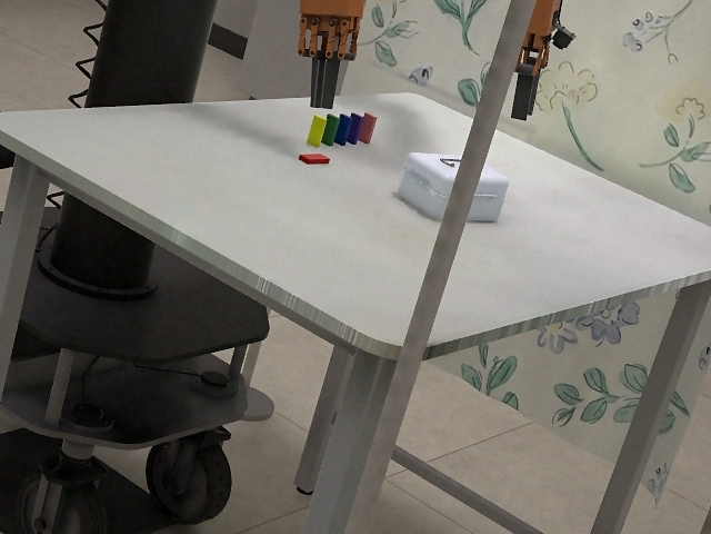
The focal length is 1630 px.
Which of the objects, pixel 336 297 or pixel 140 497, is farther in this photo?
pixel 140 497

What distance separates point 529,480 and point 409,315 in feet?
5.074

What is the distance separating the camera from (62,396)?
7.692ft

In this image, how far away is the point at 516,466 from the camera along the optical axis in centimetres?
329.0

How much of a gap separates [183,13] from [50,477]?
705 millimetres

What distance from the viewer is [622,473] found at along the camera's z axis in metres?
2.536

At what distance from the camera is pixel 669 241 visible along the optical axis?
234.6cm

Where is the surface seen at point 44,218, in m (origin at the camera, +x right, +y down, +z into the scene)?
(-0.520, -0.081, 2.726)

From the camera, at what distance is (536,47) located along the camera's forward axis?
7.269 feet

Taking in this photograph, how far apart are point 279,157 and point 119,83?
328 millimetres

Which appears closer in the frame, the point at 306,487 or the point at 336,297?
the point at 336,297

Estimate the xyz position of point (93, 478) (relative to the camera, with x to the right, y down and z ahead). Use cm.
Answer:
(-39.0, 31.6, 242.8)

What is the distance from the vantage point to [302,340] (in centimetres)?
359.2

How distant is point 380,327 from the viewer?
171.7cm

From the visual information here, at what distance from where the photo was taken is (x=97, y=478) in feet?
7.987

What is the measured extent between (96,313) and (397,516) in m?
0.797

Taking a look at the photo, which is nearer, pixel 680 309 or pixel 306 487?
pixel 680 309

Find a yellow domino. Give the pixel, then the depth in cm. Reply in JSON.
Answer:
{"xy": [318, 130], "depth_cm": 228.4}
